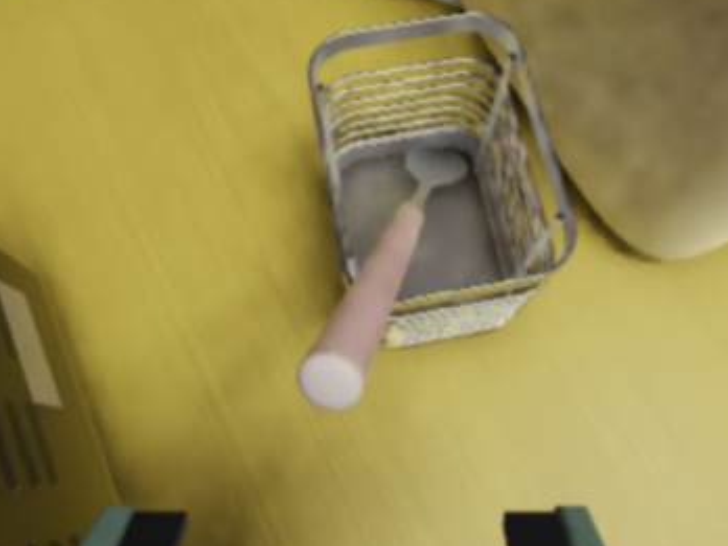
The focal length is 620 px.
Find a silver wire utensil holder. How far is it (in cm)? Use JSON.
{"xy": [452, 277], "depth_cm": 28.6}
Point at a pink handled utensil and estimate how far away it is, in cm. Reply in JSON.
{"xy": [327, 385], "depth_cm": 13.2}
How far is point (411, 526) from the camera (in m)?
0.26
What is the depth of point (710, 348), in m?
0.29
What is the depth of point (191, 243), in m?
0.30
